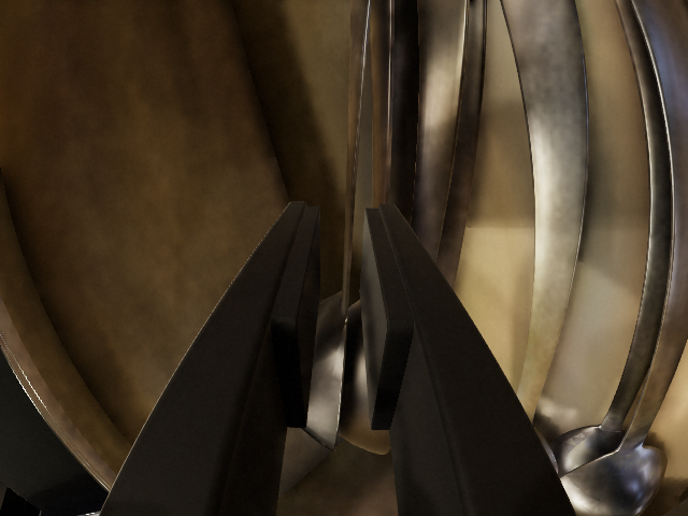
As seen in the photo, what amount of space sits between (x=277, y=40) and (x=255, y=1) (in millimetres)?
29

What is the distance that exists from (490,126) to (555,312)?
0.184 feet

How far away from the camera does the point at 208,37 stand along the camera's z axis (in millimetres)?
113

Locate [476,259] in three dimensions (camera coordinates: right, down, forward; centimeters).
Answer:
(4.3, 0.1, 9.5)

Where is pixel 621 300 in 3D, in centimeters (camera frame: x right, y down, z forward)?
(8.0, 1.2, 6.4)

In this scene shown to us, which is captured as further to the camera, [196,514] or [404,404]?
[404,404]

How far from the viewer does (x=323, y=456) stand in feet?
0.538

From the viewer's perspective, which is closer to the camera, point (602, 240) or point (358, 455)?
point (602, 240)

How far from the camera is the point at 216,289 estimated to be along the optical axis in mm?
124

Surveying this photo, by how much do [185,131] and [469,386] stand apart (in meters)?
0.133

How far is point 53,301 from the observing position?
0.250 ft

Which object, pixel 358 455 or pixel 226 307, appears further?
pixel 358 455

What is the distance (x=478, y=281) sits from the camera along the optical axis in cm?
9.8

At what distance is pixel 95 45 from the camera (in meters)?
0.077

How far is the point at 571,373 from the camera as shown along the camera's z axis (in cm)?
8.3

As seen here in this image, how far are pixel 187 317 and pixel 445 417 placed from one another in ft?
0.386

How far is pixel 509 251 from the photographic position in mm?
86
